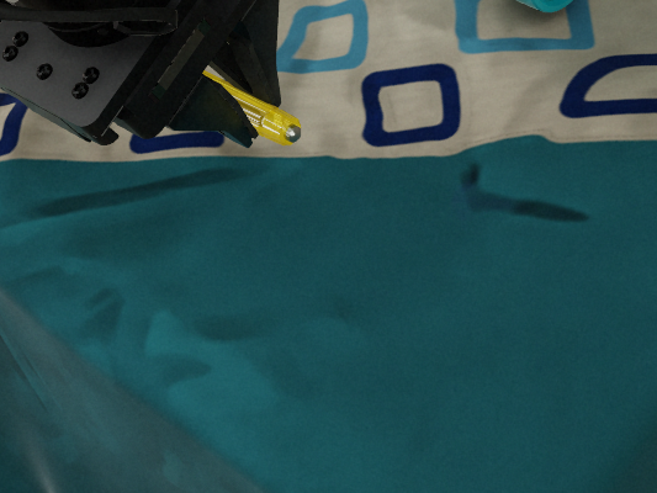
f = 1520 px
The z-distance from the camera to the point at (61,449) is 696 millimeters.
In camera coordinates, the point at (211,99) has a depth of 519 millimeters.
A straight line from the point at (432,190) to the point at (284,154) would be 68 millimeters long.
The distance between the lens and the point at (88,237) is 615 millimeters.
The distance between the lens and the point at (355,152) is 614 millimeters.
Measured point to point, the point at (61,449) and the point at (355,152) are 204 millimeters apart.
